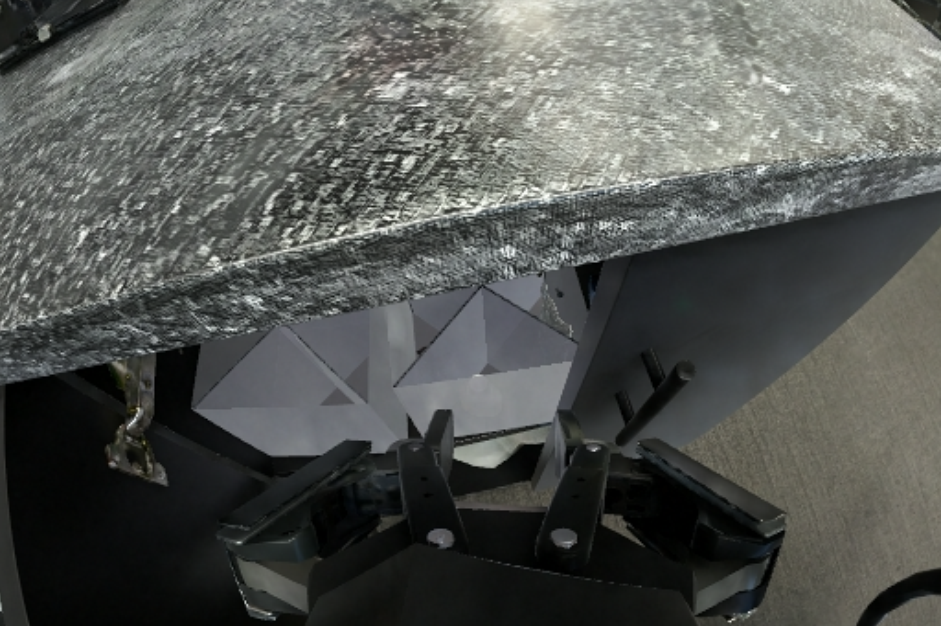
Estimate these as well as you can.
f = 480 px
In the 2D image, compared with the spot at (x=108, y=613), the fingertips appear higher.
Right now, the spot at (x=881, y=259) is 0.306 m from the gripper tips.
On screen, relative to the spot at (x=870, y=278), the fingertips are lower.
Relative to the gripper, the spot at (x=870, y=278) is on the right.
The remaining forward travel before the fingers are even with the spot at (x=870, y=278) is 0.121 m.
